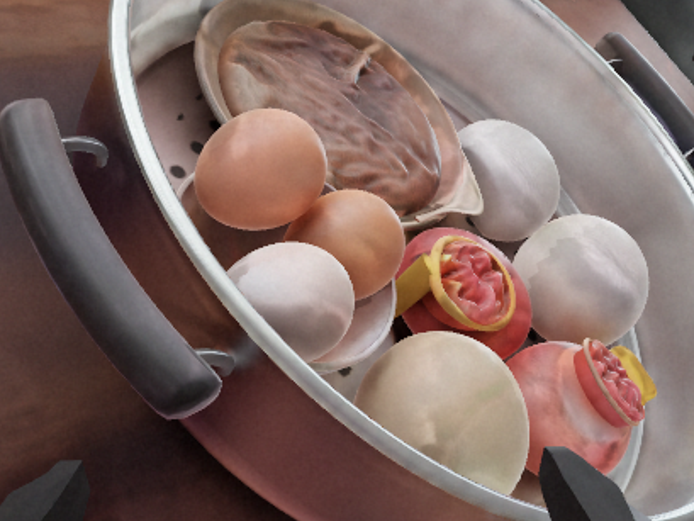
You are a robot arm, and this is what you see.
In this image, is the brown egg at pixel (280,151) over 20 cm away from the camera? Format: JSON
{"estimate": true}

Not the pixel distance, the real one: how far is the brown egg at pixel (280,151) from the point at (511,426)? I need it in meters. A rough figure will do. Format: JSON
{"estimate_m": 0.14}

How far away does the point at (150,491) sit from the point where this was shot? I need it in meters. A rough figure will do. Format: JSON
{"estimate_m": 0.27}

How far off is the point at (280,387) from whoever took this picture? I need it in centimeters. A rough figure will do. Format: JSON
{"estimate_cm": 24}

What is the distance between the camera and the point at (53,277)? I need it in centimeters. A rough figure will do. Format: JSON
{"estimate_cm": 21}

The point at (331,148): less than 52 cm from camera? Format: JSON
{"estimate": true}

